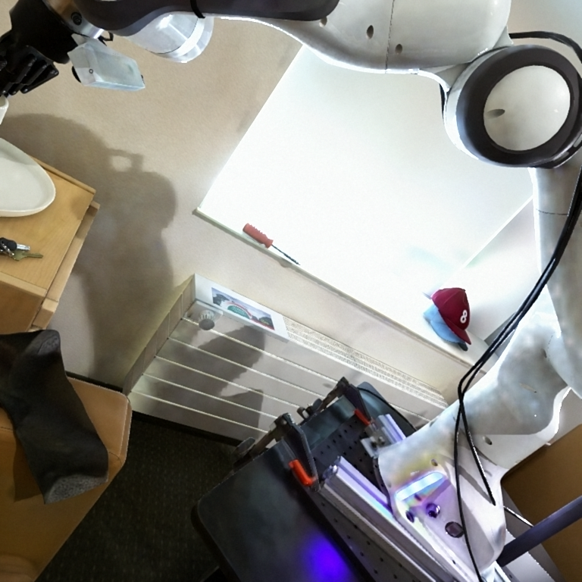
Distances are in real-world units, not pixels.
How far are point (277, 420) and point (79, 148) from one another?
0.74 metres

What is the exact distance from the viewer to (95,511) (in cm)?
112.3

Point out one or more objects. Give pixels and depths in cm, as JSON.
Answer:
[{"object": "maroon cap", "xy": [458, 314], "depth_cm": 160.7}, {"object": "keys", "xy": [8, 250], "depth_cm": 56.9}, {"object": "black cloth", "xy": [81, 464], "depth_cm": 46.0}, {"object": "screwdriver", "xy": [250, 232], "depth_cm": 111.0}]

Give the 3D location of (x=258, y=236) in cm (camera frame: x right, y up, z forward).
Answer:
(-8.6, 14.4, 111.5)

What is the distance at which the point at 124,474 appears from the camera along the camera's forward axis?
125.2cm

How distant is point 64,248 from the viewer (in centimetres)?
67.4

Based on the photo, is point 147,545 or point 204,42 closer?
point 204,42

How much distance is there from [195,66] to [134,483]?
114.3cm

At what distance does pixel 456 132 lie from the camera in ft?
1.41

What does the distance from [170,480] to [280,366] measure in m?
0.52

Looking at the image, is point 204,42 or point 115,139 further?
point 115,139

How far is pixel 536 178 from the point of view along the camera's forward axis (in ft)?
1.52

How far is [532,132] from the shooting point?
1.191ft

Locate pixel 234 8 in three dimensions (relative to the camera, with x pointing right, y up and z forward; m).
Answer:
(-0.051, 0.256, 0.380)

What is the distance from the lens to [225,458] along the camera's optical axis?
1535 mm

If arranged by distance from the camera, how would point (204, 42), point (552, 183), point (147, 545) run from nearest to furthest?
point (552, 183)
point (204, 42)
point (147, 545)

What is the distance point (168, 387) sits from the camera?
3.954ft

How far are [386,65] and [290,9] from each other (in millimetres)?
120
